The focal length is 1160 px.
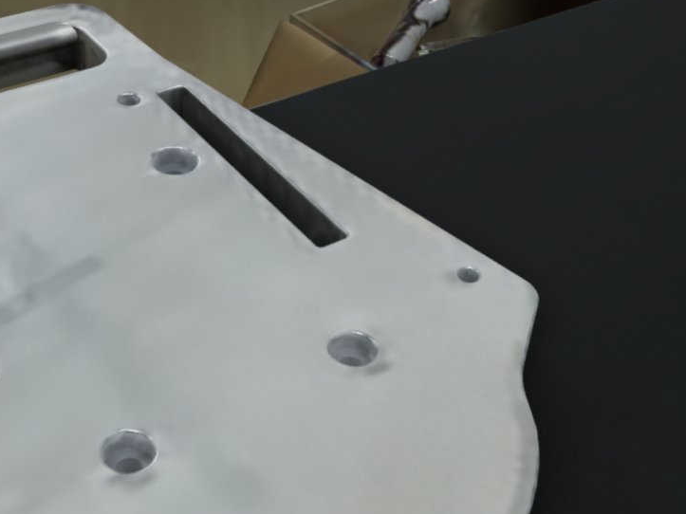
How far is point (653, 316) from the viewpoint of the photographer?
14.39 inches

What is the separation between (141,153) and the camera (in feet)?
1.218

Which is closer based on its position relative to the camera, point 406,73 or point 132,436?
point 132,436

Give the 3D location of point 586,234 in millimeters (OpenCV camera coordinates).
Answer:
(82, -8, 395)

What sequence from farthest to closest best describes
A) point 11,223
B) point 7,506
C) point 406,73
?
point 406,73
point 11,223
point 7,506

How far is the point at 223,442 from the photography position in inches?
11.10

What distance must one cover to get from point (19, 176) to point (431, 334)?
0.449 ft

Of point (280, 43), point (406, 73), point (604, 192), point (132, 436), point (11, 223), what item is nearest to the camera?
point (132, 436)

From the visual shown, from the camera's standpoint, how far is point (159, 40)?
1919 millimetres

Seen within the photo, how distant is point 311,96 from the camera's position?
44.5 centimetres

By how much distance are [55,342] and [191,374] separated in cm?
3.7

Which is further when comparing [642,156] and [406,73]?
[406,73]

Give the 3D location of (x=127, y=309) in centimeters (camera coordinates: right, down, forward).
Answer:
(-5.9, 1.4, 31.4)

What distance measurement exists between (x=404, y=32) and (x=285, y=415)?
0.719 metres

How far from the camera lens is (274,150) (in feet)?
1.247

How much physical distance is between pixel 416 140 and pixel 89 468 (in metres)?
0.202

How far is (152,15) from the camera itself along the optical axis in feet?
6.500

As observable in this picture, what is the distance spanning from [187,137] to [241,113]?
0.079 feet

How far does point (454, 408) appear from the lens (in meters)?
0.299

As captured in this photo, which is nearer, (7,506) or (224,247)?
(7,506)

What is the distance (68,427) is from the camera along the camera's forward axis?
28.0 cm

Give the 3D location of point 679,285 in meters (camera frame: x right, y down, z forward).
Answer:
(0.109, 0.009, 0.378)

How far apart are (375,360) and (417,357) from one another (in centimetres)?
1.2
